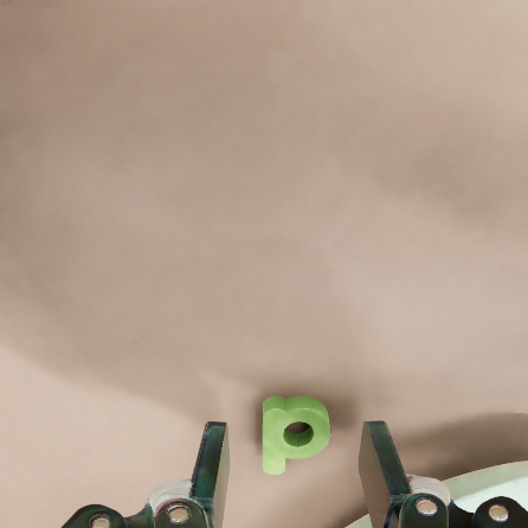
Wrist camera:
Should you shift left or right to be lined up with the spot at pixel (17, 324)? Answer: left
Quick one: depth of the spot at pixel (17, 324) in centimetres? Answer: around 12.7 cm
How far do the arm's fingertips sit from the spot at pixel (347, 276) in centimetres? Answer: around 5.9 cm
